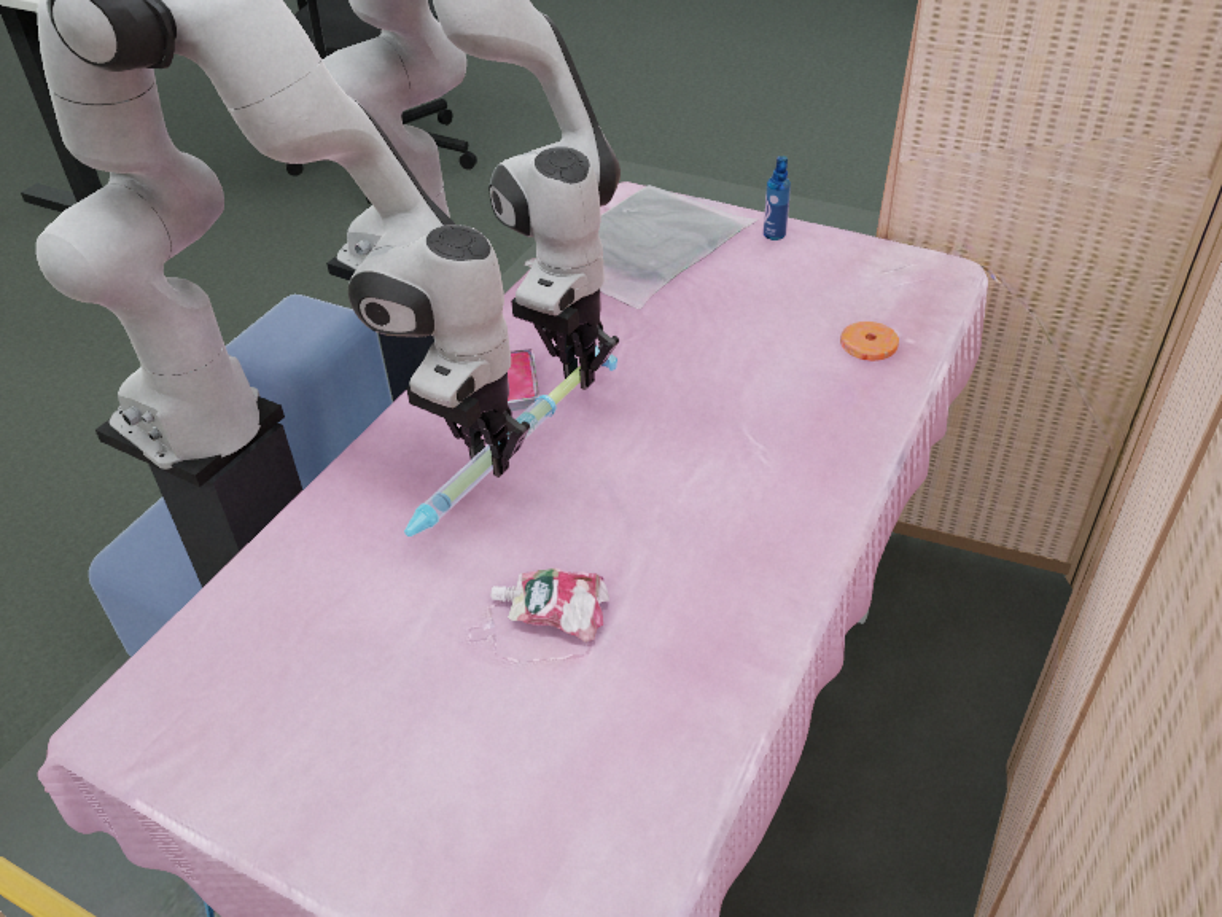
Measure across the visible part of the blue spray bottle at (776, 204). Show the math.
Actual span ≈ 12.0 cm
Opposite edges: (773, 240), (779, 173)
Apparent span = sqrt((779 - 773)^2 + (240 - 173)^2) = 67 px
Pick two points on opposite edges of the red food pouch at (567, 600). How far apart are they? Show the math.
Actual span ≈ 11.2 cm
Opposite edges: (517, 586), (601, 611)
Apparent span = sqrt((601 - 517)^2 + (611 - 586)^2) = 88 px
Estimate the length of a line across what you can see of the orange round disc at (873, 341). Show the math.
Actual span ≈ 9.0 cm
Opposite edges: (840, 341), (898, 341)
Apparent span = 898 - 840 = 58 px
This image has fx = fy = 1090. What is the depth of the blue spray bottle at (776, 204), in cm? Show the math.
Distance from the camera = focal length * actual span / apparent span = 1090 * 12.0 / 67 = 195.2 cm
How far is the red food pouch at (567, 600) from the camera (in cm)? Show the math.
Distance from the camera = focal length * actual span / apparent span = 1090 * 11.2 / 88 = 138.7 cm
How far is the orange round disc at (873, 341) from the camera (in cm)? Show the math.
Distance from the camera = focal length * actual span / apparent span = 1090 * 9.0 / 58 = 169.1 cm
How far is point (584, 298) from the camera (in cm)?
144.4
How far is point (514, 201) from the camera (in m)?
1.39
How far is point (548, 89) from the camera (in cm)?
144.2
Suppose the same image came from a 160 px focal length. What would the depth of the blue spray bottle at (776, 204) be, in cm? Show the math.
Distance from the camera = focal length * actual span / apparent span = 160 * 12.0 / 67 = 28.7 cm
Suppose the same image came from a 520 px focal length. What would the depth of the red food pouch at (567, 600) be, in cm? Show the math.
Distance from the camera = focal length * actual span / apparent span = 520 * 11.2 / 88 = 66.2 cm
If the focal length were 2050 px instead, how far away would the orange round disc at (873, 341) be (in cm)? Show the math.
Distance from the camera = focal length * actual span / apparent span = 2050 * 9.0 / 58 = 318.1 cm
